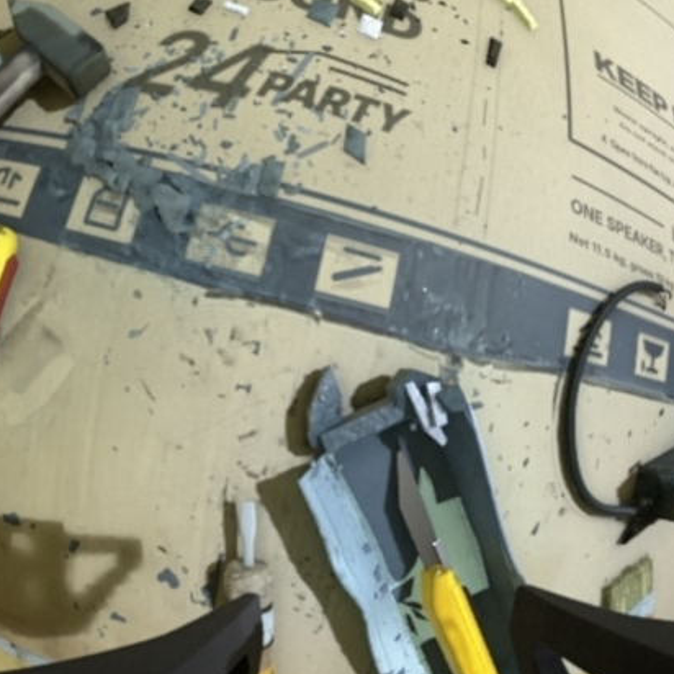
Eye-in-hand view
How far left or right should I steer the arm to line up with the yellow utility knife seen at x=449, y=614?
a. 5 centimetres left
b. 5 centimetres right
b.
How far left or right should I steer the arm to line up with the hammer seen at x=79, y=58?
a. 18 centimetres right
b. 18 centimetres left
b.
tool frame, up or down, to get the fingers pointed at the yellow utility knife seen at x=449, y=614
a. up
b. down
b.
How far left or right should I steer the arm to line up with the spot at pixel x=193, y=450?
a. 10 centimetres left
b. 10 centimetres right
a.
